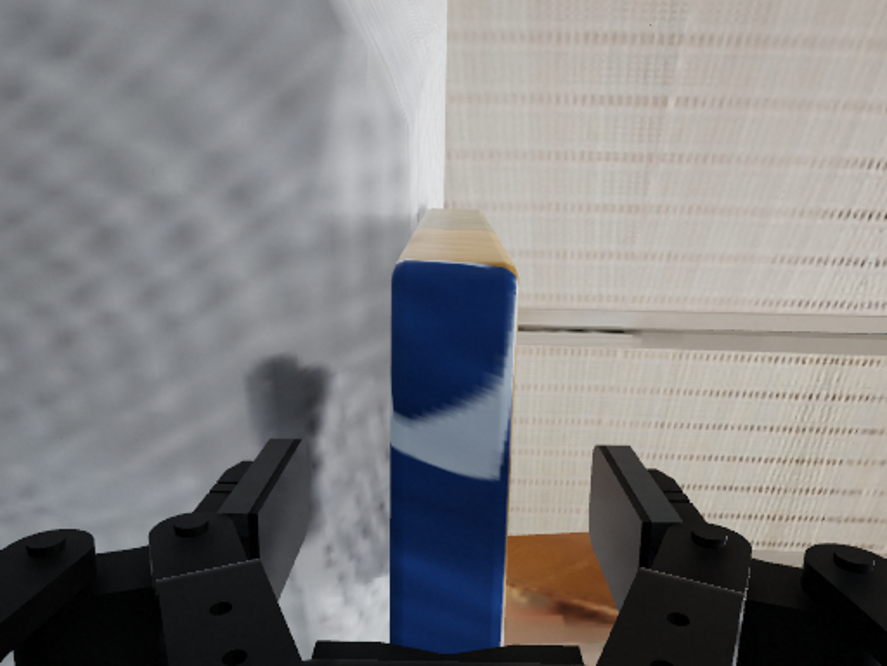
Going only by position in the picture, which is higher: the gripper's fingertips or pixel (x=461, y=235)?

Pixel (x=461, y=235)

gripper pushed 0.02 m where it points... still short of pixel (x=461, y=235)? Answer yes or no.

Yes

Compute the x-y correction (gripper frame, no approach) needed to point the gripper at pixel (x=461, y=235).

0.003 m to the right, 0.050 m up

